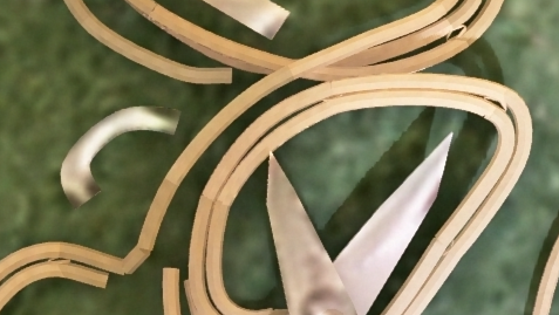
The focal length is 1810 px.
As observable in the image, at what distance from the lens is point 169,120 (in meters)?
0.351

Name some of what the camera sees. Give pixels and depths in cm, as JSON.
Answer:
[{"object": "scissors", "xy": [339, 286], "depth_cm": 34.1}]

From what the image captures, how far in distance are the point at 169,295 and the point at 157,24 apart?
0.174 ft

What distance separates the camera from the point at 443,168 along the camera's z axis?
345 millimetres

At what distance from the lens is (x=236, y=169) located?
348mm

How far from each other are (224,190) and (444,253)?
44mm

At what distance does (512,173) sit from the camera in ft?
1.121

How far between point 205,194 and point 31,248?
0.035 metres

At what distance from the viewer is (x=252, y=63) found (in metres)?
0.349

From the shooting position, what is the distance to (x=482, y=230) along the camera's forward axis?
1.124 feet

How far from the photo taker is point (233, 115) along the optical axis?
34.6cm

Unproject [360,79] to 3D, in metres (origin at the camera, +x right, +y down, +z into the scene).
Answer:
(0.015, -0.015, 0.345)

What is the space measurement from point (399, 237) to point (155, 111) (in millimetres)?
53

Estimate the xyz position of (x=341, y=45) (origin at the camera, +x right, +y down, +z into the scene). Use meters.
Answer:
(0.012, -0.022, 0.348)

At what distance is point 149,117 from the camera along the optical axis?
35.0 cm
